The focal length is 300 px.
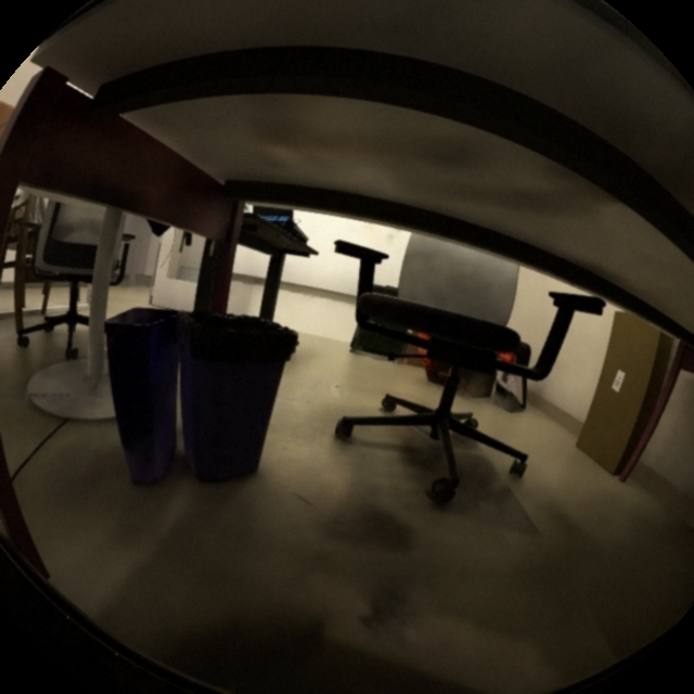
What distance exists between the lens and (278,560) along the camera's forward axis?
0.45 metres

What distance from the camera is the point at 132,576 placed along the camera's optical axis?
0.967 ft

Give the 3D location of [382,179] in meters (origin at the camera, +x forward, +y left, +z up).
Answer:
(0.473, -0.063, 0.300)

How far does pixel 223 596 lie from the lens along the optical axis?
1.093 feet

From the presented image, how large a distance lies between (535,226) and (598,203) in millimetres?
185

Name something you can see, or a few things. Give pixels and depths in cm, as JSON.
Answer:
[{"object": "desk chair", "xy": [460, 277], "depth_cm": 109.0}, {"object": "blue bin", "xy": [146, 436], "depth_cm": 50.3}, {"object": "grey office chair", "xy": [74, 233], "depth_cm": 92.5}]

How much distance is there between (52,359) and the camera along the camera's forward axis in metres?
0.90

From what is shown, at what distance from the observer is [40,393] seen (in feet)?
2.00

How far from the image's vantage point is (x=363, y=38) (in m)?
0.15

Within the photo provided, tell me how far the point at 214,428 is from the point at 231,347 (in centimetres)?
19.1

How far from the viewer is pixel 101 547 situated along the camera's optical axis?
31.4 cm

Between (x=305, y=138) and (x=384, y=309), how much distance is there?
0.54 meters

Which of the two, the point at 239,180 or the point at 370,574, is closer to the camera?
the point at 370,574

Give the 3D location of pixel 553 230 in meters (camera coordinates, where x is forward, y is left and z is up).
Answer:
(0.444, -0.396, 0.224)

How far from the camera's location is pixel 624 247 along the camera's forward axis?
0.36 metres

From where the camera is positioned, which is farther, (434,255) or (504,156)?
(434,255)

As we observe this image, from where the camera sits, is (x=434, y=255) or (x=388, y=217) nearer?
(x=388, y=217)

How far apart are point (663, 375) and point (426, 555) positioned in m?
1.41
